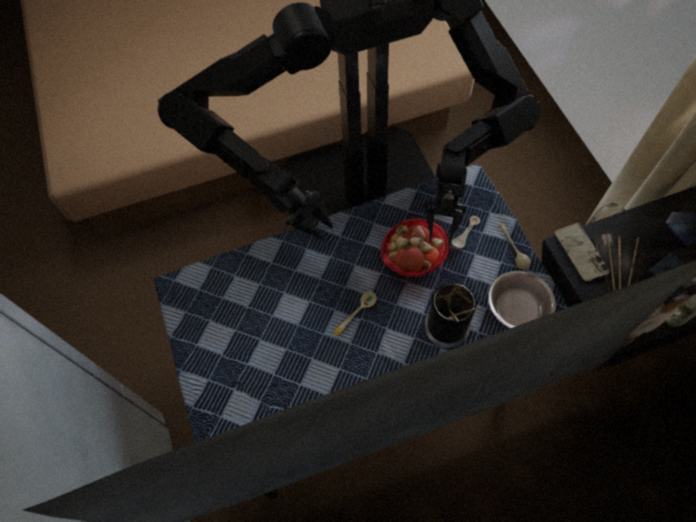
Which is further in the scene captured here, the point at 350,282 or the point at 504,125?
the point at 350,282

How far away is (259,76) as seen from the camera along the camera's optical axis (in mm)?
1459

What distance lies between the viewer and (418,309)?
1.624 m

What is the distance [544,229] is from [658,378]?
74.7 centimetres

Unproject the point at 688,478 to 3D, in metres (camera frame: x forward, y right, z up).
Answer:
(2.098, 1.209, -0.771)

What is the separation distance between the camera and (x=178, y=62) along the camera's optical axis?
249.4cm

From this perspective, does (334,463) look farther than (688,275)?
Yes

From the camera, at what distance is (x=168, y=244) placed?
2.619m

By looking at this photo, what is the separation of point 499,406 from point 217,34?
76.43 inches

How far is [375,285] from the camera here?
1663mm

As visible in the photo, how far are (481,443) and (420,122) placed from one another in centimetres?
144.9

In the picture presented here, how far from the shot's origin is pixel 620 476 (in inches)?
83.00

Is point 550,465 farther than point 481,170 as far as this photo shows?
Yes

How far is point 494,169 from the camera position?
108.05 inches

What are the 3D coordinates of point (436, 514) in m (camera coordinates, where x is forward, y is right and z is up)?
(2.072, 0.310, -0.889)

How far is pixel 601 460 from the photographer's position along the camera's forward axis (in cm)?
213.5

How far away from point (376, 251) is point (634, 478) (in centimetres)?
129.6
